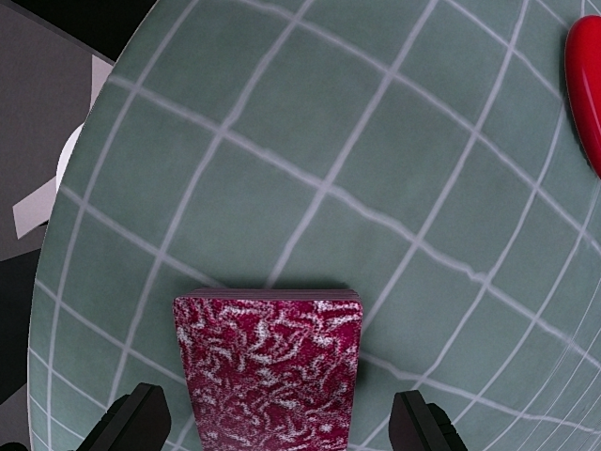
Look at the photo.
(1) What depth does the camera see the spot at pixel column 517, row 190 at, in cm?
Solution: Maybe 10 cm.
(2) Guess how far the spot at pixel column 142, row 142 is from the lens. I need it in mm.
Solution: Roughly 92 mm from the viewpoint.
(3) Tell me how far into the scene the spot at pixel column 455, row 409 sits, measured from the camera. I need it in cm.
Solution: Maybe 11 cm.
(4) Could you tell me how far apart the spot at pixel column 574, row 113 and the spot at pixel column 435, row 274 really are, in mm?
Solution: approx 102 mm
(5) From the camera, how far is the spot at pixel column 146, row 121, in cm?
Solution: The depth is 9 cm.
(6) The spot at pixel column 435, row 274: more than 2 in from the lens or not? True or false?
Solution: true
